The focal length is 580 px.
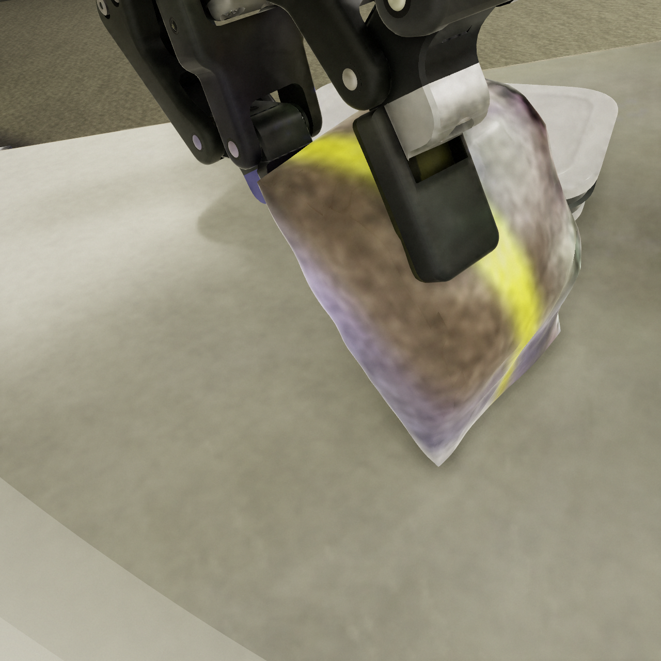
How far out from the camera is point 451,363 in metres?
0.132

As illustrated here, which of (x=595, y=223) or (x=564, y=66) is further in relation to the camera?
(x=564, y=66)

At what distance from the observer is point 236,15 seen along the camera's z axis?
0.137 m

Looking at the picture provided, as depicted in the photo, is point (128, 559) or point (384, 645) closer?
point (384, 645)

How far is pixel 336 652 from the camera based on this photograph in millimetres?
144

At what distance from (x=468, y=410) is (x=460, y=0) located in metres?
0.096

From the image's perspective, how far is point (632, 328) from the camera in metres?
0.211

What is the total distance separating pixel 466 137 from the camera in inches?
5.29

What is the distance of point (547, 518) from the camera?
0.163 metres

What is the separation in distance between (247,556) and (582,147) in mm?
211

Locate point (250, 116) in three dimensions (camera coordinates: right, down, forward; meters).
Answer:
(-0.021, -0.056, 0.153)

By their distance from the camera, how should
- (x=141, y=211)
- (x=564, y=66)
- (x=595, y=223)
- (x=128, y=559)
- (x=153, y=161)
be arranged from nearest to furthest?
(x=128, y=559) → (x=595, y=223) → (x=141, y=211) → (x=153, y=161) → (x=564, y=66)

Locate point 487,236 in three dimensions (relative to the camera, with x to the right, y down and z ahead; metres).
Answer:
(0.034, -0.020, 0.126)

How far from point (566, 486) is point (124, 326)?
182mm

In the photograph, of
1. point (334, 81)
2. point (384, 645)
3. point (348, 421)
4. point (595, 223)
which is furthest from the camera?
point (595, 223)

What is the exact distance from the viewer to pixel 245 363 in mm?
223

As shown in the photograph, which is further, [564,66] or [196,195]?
[564,66]

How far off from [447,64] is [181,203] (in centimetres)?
24.3

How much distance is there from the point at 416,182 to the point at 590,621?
0.374 ft

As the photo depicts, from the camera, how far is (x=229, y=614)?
15.4 centimetres

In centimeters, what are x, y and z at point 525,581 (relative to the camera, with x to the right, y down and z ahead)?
(5.1, 6.5, 15.1)

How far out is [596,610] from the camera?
14.4 cm

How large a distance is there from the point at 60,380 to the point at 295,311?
0.097m
